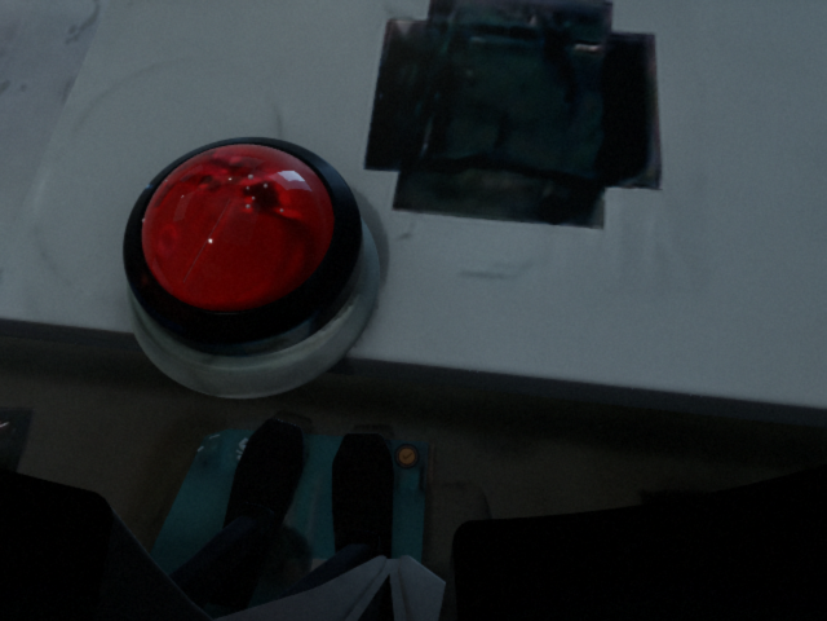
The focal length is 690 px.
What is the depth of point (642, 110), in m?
0.36
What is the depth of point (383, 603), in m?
0.08
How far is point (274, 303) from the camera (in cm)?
27.3
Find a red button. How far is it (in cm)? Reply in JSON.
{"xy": [282, 277], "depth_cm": 27.1}
